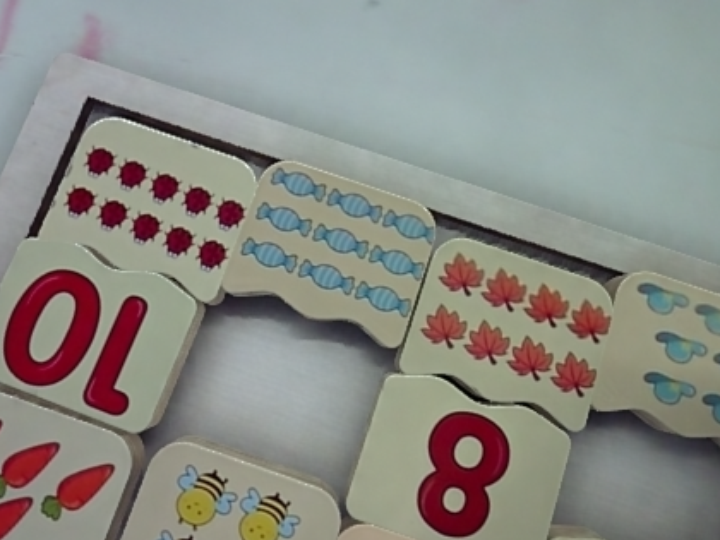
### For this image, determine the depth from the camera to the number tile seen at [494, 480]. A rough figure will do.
8 centimetres

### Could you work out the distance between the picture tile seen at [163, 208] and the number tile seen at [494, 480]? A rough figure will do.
8 centimetres

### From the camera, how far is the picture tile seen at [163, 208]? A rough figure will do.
8 centimetres

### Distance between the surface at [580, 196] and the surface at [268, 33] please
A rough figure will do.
8 centimetres

